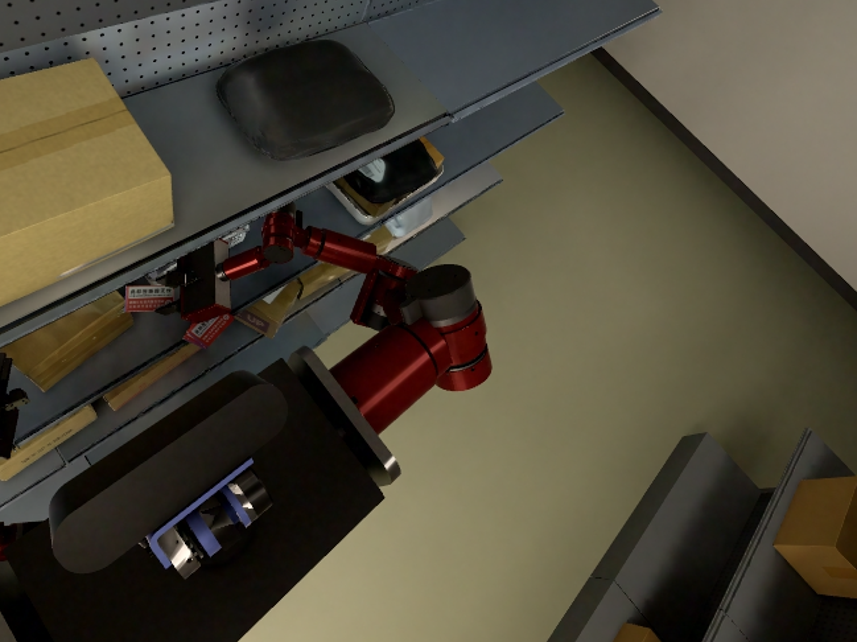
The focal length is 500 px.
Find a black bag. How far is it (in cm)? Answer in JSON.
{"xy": [345, 105], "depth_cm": 84.9}
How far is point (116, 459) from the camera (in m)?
0.32
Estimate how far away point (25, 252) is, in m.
0.58
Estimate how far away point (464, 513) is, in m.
2.16
